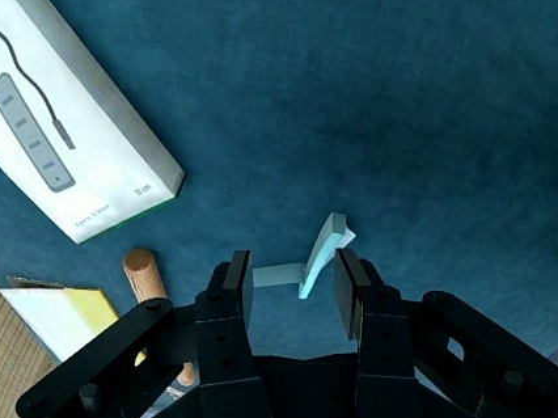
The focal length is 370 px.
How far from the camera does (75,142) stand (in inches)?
7.62

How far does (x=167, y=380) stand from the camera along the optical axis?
10.2 centimetres

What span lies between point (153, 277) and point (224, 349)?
226 mm

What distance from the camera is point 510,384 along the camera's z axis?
6.8 centimetres

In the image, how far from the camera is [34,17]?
146mm

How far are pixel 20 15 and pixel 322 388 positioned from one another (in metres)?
0.210

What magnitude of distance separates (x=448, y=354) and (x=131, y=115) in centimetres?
19.6

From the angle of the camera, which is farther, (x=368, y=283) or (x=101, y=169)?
(x=101, y=169)

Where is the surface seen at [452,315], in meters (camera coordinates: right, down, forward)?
(0.050, 0.029, 0.097)

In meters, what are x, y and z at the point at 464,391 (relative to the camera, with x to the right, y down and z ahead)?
(0.053, 0.050, 0.087)

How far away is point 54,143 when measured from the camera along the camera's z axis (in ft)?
0.640

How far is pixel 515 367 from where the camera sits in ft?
0.235

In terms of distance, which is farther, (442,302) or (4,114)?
(4,114)

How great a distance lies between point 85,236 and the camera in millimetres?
250

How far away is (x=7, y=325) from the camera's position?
0.813 m

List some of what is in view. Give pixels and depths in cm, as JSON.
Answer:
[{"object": "light blue bent strip", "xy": [260, 281], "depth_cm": 27.5}, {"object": "brown wooden stick", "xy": [142, 269], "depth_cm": 27.1}]

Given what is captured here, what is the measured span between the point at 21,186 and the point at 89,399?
0.218m

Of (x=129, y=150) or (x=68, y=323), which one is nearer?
(x=129, y=150)
